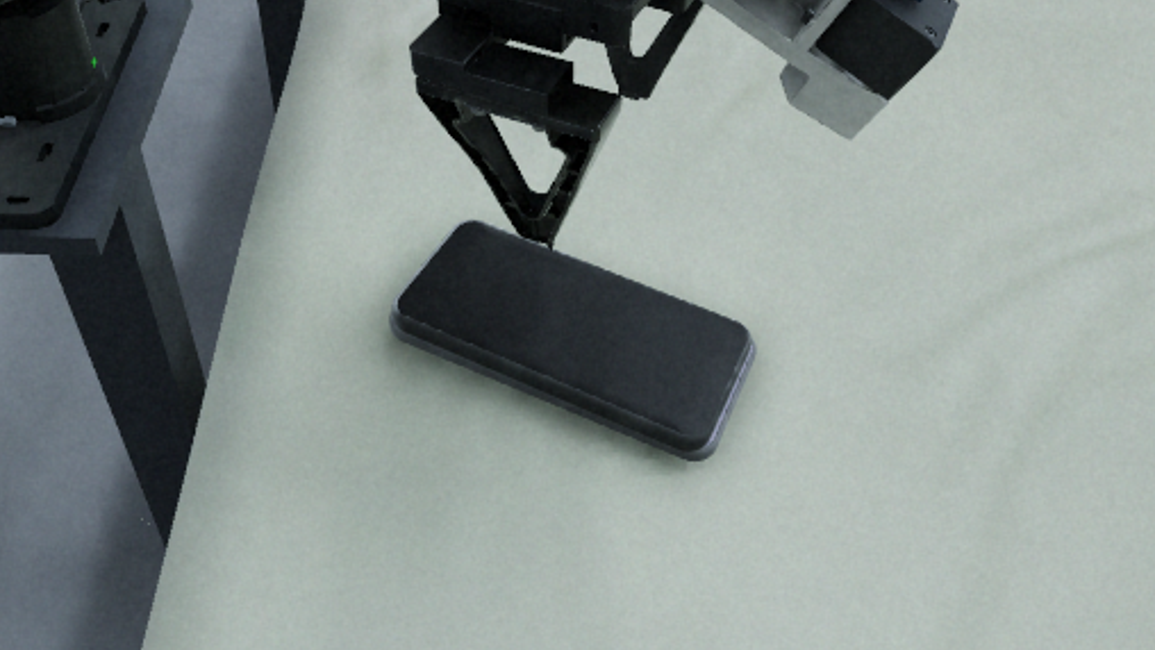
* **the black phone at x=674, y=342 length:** 15.6 cm
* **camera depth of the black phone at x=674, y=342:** 46.5 cm
